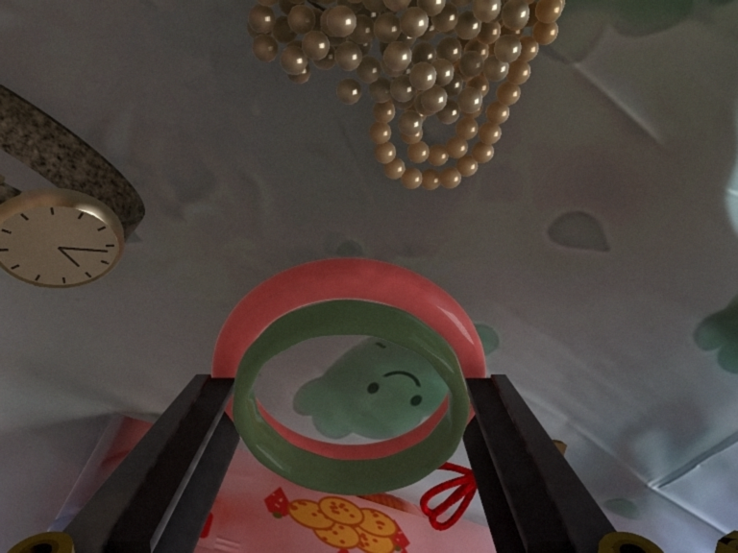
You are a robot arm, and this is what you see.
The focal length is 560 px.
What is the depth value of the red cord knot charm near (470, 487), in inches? 7.7in, roughly.
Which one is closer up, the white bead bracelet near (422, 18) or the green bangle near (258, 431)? That would be the white bead bracelet.
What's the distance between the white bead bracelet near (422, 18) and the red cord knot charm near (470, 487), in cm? The distance is about 15.5cm.
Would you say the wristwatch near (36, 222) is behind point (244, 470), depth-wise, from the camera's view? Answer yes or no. no
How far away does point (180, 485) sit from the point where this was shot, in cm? It's roughly 11.5cm from the lens.
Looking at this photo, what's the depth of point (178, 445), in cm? 12.9cm or so.
